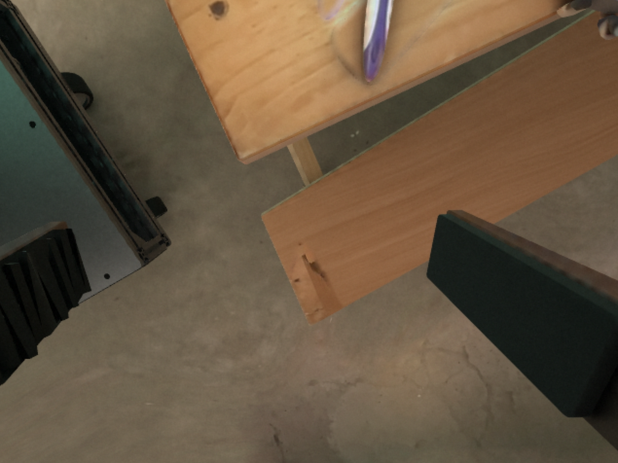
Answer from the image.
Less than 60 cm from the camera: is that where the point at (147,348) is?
no
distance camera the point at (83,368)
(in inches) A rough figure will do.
around 36 in
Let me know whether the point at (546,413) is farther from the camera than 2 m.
no
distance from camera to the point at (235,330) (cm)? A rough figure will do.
around 97 cm
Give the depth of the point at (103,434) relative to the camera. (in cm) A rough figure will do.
around 97 cm
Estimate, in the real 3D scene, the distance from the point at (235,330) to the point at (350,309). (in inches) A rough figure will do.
around 15 in
